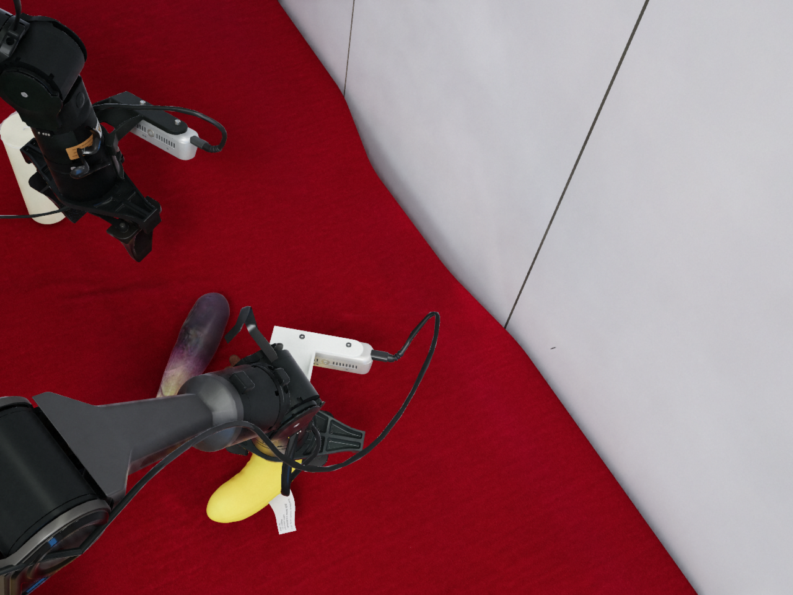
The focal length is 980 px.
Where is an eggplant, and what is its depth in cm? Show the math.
Pixel: (184, 354)
Endpoints: (176, 341), (213, 356)
Size in the image = sqrt((213 - 176)^2 + (356 - 341)^2) = 40 px
Actual size ≈ 4.6 cm
Depth = focal length * actual size / size in the image = 980 * 4.6 / 40 = 112.7 cm
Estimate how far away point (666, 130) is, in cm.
79.8
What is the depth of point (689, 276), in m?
0.850
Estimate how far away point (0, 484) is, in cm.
55.2
